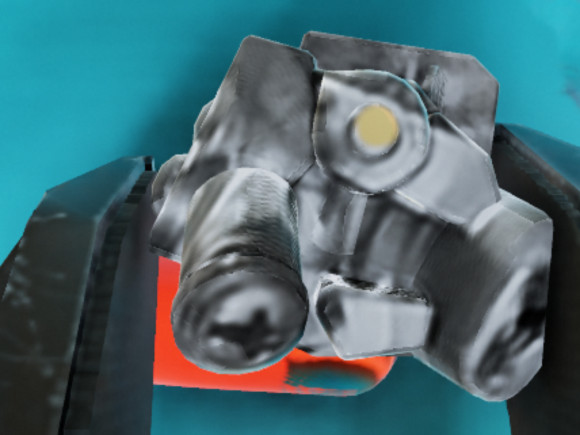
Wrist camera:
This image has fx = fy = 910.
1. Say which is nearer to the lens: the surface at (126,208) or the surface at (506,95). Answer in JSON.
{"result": "surface at (126,208)"}
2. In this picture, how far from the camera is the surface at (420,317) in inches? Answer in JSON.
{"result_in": 3.1}
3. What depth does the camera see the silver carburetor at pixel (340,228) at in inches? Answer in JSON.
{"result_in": 3.2}
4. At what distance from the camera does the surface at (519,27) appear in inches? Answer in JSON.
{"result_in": 5.7}
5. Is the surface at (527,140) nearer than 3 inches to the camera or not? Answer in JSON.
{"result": false}
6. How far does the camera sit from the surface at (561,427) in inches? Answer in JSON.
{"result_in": 2.9}
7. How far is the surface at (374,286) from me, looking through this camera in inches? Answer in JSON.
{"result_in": 3.2}
